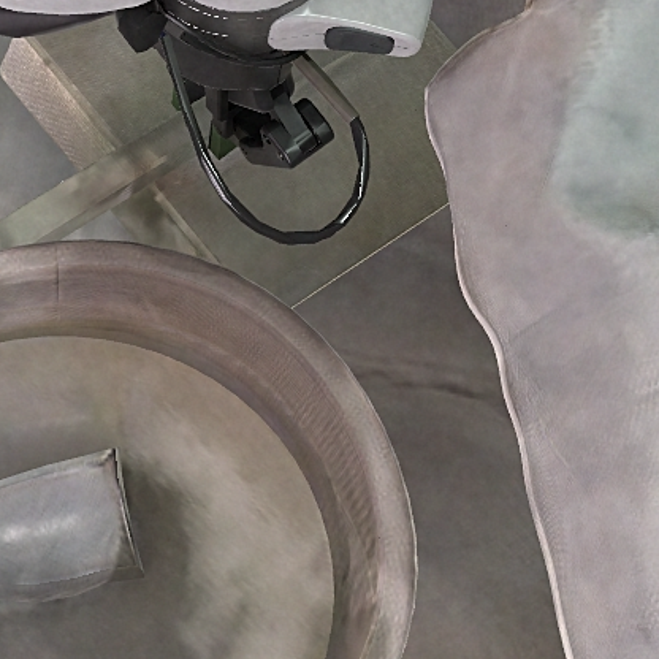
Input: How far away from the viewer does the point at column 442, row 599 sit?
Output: 1.34 m
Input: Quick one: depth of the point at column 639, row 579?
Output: 1.05 m
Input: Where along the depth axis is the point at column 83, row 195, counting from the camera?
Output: 1.29 m
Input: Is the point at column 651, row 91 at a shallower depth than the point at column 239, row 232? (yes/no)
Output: yes
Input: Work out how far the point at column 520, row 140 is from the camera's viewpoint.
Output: 1.10 m
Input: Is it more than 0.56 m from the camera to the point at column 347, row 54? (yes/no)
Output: yes
